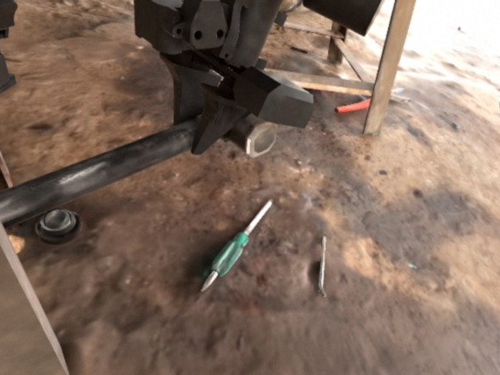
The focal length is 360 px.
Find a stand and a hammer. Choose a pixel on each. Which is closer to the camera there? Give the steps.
Stand: at (396, 20), depth ~ 56.3 cm
Hammer: at (179, 136), depth ~ 32.4 cm
Depths: 32.4 < 56.3
Answer: hammer
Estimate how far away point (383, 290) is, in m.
0.424
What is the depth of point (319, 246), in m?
0.440
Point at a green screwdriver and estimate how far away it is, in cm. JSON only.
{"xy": [231, 250], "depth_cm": 38.9}
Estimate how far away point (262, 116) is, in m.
0.254
